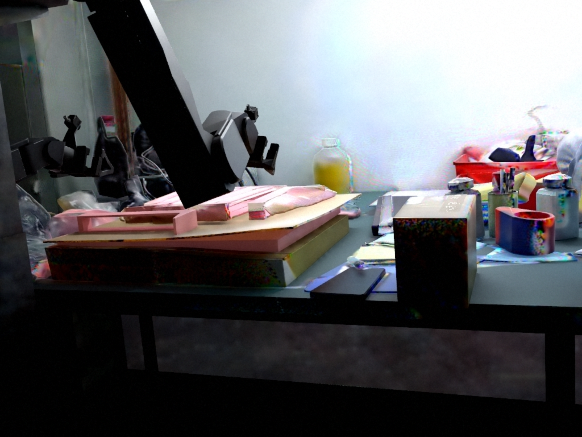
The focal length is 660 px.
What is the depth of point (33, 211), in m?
1.844
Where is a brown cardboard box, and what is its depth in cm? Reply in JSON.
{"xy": [437, 234], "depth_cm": 102.5}
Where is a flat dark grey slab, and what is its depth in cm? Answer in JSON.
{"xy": [345, 283], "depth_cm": 117.5}
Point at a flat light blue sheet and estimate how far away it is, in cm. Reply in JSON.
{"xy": [557, 256], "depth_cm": 128.1}
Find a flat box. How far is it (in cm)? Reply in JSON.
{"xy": [170, 269], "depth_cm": 130.1}
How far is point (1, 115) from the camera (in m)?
0.980
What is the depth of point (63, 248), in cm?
138.6
